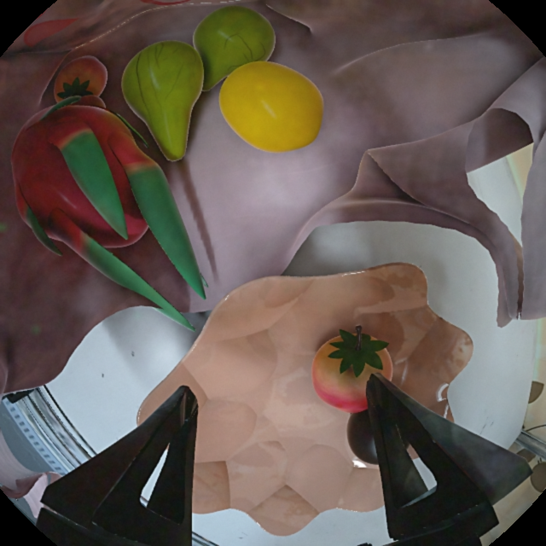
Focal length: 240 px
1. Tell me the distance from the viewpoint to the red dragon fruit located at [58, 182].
83 millimetres
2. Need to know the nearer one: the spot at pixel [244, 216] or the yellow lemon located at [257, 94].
The yellow lemon located at [257, 94]
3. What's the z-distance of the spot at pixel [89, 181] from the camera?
88 millimetres
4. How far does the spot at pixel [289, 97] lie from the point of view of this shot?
112 millimetres
